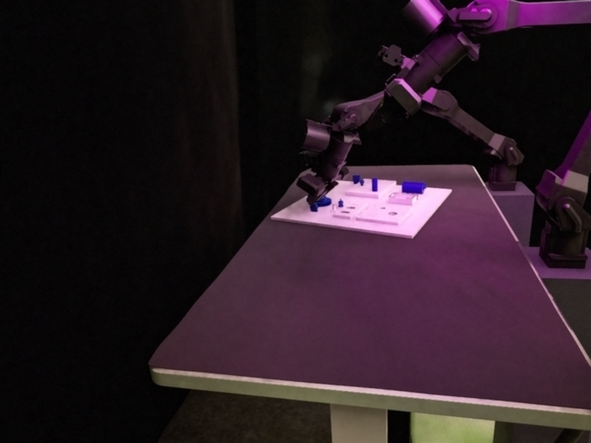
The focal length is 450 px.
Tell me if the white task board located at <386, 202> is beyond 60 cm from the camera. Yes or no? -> yes
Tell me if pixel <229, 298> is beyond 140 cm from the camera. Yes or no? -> no
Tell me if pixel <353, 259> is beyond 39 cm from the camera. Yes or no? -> yes
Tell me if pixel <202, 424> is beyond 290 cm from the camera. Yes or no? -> no
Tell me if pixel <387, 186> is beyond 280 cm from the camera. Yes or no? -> no
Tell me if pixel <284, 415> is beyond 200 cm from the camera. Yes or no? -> no
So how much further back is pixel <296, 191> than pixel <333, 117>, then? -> 33 cm
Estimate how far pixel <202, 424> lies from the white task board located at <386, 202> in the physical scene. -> 108 cm
